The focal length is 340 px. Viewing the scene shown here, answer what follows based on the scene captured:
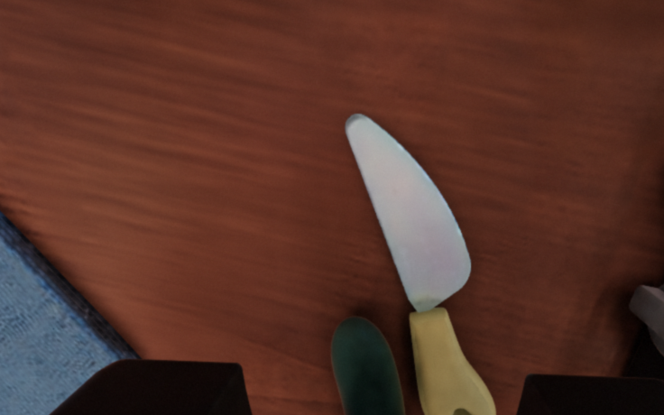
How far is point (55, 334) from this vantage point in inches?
5.85

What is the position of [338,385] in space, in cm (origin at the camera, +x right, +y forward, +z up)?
(0.4, 12.5, -6.3)

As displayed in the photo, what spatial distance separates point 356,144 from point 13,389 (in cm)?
17.3

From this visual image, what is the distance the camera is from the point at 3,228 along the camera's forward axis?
14.5 cm

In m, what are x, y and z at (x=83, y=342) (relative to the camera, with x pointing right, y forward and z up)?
(-0.095, 0.148, -0.052)

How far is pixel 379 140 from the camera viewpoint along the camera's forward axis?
11.6 centimetres

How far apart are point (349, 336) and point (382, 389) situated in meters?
0.02

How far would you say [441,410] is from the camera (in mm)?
127

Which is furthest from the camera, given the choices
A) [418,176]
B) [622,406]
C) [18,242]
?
[18,242]

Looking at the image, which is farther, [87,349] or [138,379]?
[87,349]

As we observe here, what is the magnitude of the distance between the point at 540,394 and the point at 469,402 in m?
0.10

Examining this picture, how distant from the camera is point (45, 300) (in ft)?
0.48

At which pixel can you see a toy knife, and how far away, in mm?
(456,406), 125 mm

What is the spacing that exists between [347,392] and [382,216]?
2.44 inches

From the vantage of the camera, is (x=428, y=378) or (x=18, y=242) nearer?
(x=428, y=378)

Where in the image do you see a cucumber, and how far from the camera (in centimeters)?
(380,412), 12.0 centimeters

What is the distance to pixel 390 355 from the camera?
0.409 ft

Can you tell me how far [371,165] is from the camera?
4.66 inches

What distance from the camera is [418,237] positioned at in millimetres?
121
